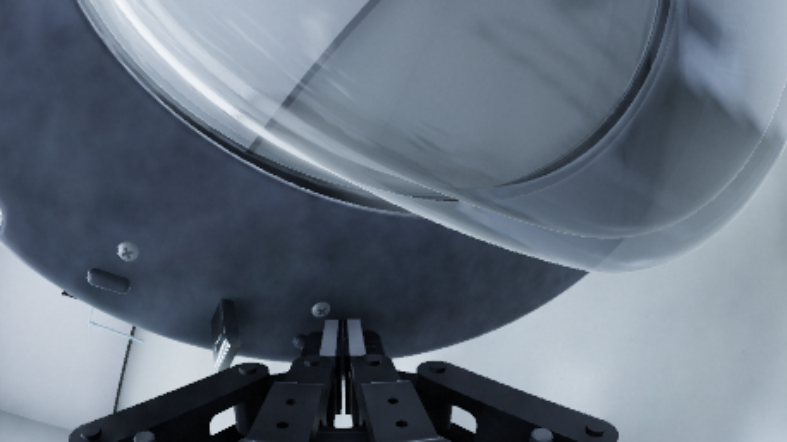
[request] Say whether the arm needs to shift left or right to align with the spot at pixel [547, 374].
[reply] right
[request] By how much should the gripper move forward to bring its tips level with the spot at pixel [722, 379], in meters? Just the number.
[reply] 0.102
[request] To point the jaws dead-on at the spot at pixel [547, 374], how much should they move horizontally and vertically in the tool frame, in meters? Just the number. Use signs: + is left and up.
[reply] (-0.283, -0.183)
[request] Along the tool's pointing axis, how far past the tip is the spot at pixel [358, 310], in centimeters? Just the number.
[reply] 1.2
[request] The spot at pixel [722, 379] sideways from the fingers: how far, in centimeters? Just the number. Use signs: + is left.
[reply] -42.1
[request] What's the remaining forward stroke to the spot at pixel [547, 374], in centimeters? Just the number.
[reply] 29.6
